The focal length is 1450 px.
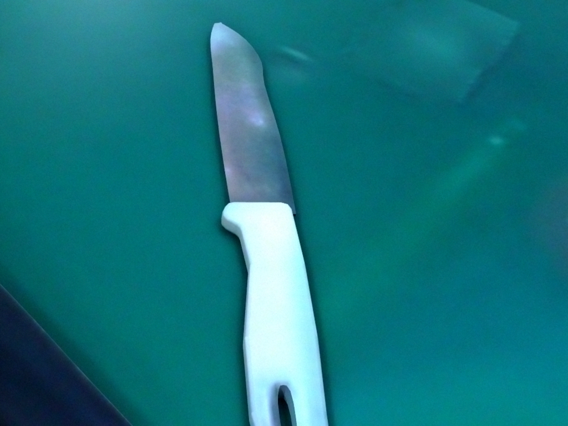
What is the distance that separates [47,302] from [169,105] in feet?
0.294

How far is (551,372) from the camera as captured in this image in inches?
15.75

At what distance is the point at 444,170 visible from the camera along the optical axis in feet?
1.482

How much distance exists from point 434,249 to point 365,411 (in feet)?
0.215

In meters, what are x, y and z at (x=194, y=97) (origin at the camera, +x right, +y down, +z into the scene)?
(-0.028, -0.037, 0.459)

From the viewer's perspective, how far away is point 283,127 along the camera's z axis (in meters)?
0.455

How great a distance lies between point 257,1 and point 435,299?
14.0 centimetres

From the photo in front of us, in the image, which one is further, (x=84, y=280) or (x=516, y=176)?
(x=516, y=176)

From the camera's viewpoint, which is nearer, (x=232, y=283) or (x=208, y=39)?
(x=232, y=283)

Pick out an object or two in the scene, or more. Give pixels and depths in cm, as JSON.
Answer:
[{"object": "white handled knife", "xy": [263, 214], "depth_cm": 41.8}]

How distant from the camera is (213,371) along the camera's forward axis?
1.259ft

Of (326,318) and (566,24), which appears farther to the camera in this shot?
(566,24)

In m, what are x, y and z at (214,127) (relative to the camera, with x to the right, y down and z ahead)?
(-0.022, -0.026, 0.450)

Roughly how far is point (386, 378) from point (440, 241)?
56mm

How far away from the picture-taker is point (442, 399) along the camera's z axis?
388mm

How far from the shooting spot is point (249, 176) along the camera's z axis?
1.418 feet

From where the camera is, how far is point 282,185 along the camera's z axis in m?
0.431

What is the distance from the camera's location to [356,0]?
19.96 inches
